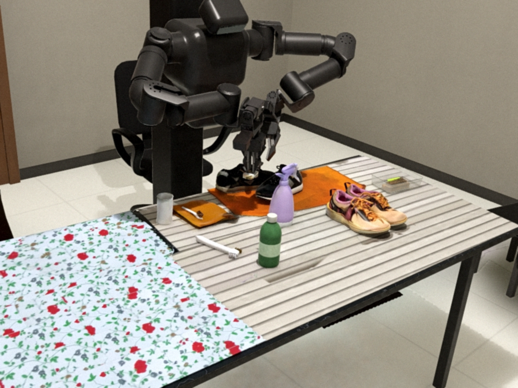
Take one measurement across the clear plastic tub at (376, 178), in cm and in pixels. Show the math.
Real size: about 19.7 cm
Edges: (372, 185), (420, 175)
Apparent size = sqrt((420 - 372)^2 + (185 - 175)^2) = 49 px
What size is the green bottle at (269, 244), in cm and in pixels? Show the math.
Real size: about 16.5 cm
Edges: (268, 268), (272, 213)
Apparent size = sqrt((272 - 268)^2 + (268 - 213)^2) = 55 px
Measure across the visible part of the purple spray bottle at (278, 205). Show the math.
Real size: about 8.0 cm
Edges: (269, 205), (293, 205)
Apparent size = 293 - 269 = 24 px
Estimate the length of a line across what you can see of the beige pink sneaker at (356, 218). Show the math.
Real size: about 11.3 cm
Edges: (352, 230), (364, 199)
Apparent size = sqrt((364 - 352)^2 + (230 - 199)^2) = 33 px
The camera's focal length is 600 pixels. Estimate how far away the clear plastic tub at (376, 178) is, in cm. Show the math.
Distance = focal length * real size / apparent size = 600 * 19.7 / 49 = 241.2 cm
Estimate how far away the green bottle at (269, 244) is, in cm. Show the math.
Distance = focal length * real size / apparent size = 600 * 16.5 / 55 = 180.0 cm
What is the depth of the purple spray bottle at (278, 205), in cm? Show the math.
Distance = focal length * real size / apparent size = 600 * 8.0 / 24 = 200.0 cm
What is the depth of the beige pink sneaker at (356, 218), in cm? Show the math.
Distance = focal length * real size / apparent size = 600 * 11.3 / 33 = 205.5 cm
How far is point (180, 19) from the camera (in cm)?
209.2
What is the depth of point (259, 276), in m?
1.706
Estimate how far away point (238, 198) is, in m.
2.166
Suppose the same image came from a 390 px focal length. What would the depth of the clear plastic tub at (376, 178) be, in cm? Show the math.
Distance = focal length * real size / apparent size = 390 * 19.7 / 49 = 156.8 cm
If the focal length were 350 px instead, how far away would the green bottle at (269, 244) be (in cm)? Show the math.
Distance = focal length * real size / apparent size = 350 * 16.5 / 55 = 105.0 cm
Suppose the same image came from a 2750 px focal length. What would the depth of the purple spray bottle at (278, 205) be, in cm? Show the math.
Distance = focal length * real size / apparent size = 2750 * 8.0 / 24 = 916.7 cm
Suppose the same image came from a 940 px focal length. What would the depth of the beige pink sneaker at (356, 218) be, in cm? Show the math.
Distance = focal length * real size / apparent size = 940 * 11.3 / 33 = 321.9 cm
